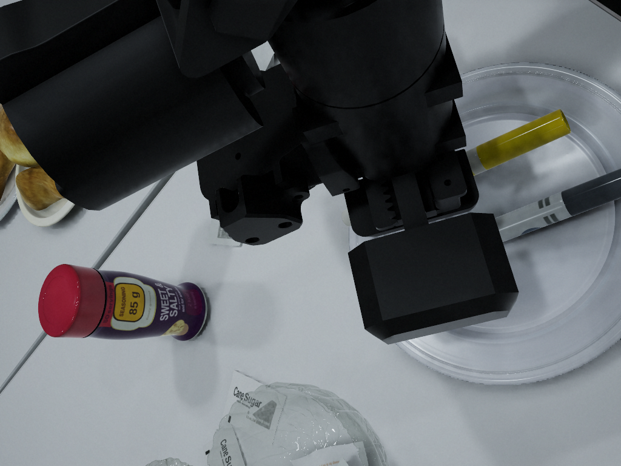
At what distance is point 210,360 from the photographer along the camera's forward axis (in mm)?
460

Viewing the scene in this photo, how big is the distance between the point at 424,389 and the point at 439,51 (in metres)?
0.226

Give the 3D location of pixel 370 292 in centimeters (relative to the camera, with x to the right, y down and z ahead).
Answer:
(2.4, 2.4, 23.0)

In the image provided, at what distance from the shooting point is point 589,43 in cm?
33.0

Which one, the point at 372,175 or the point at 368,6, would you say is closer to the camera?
the point at 368,6

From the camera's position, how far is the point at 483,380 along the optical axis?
320 millimetres

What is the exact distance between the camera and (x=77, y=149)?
16.0cm

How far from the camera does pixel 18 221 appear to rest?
67.9 cm

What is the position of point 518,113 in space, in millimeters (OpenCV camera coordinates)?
(124, -71, 344)

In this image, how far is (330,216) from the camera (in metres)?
0.416

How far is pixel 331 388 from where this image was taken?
0.390 metres

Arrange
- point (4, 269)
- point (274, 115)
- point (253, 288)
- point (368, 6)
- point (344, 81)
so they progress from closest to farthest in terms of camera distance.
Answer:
point (368, 6)
point (344, 81)
point (274, 115)
point (253, 288)
point (4, 269)

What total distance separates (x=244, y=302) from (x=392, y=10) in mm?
327

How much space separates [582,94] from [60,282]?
344mm

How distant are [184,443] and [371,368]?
18.3cm

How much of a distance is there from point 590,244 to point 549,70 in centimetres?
10.2

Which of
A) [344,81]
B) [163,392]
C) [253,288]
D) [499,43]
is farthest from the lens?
[163,392]

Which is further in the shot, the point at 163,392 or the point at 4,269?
the point at 4,269

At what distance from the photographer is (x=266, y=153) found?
231 millimetres

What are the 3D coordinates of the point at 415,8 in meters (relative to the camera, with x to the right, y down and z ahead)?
(0.029, -0.062, 0.158)

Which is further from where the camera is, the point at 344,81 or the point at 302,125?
the point at 302,125

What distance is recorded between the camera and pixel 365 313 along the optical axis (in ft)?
0.764

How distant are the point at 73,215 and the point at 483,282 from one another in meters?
0.508
